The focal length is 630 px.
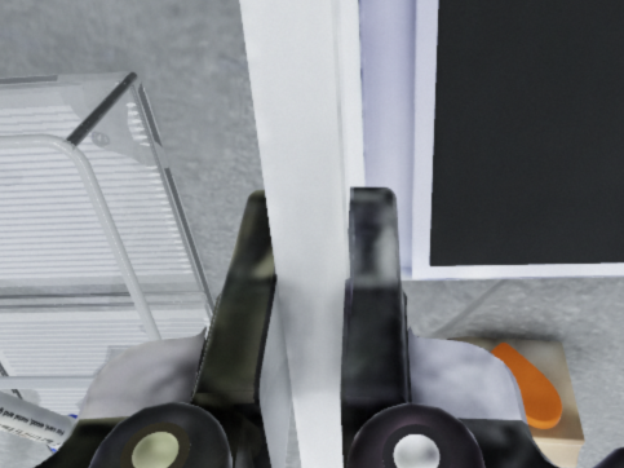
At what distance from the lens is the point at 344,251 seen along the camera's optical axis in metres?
0.074

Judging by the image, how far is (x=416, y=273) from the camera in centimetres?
23.1

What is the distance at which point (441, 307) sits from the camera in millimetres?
262

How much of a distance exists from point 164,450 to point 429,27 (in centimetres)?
14.8

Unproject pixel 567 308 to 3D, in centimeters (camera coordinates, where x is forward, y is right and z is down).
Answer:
(26.0, 10.7, 3.1)

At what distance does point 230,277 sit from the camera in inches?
3.12

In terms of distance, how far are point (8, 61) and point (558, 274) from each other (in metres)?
0.207

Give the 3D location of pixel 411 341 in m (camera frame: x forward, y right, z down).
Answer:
(0.073, 0.012, 0.012)

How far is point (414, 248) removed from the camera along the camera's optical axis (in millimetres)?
224

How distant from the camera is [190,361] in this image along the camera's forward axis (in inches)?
2.87

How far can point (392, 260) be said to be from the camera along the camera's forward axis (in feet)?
0.262

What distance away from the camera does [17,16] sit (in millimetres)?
212

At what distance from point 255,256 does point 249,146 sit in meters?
0.155

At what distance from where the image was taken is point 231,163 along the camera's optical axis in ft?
0.779

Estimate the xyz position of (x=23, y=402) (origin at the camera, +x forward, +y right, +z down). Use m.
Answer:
(0.275, -0.114, 0.066)
